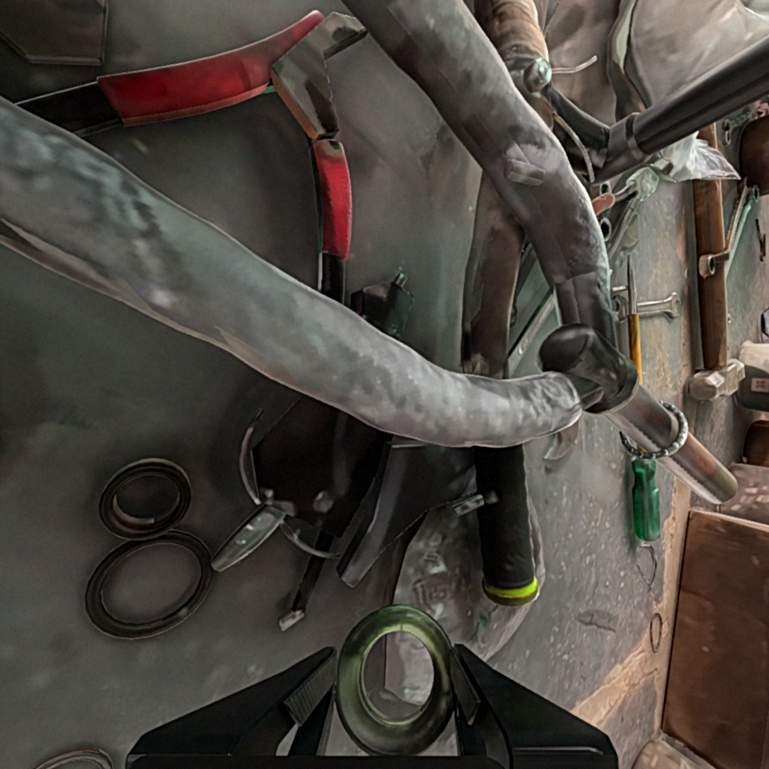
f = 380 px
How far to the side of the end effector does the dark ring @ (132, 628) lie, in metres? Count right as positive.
-0.111
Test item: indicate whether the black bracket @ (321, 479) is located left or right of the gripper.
left
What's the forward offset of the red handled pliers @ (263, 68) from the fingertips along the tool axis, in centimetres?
0.8
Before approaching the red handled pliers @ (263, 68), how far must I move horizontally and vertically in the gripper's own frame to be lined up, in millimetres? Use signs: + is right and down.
[-59, -245]
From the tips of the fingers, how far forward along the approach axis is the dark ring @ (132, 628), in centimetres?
1.6
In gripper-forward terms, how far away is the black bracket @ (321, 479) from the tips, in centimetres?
3.8
